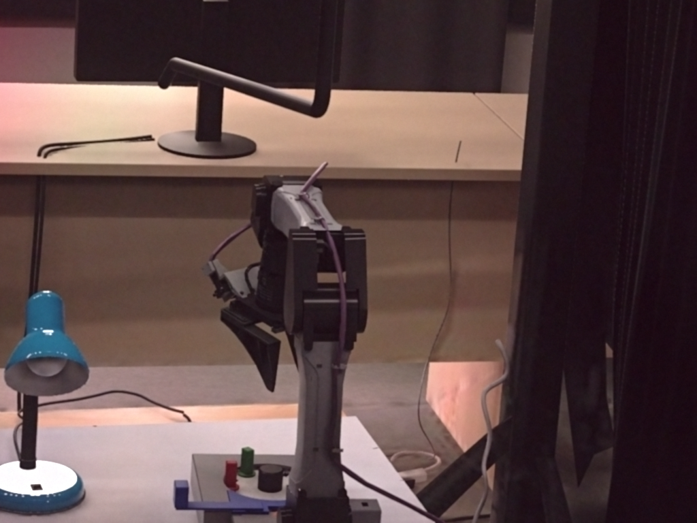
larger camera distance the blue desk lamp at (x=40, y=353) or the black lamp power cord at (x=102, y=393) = black lamp power cord
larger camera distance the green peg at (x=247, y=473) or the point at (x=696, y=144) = point at (x=696, y=144)
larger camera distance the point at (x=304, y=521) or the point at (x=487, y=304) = point at (x=487, y=304)
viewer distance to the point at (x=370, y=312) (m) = 4.74
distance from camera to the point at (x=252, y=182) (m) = 4.61
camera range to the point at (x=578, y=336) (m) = 4.49
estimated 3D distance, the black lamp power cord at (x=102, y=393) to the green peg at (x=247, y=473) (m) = 0.45
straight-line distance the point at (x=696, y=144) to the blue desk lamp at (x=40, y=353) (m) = 1.41
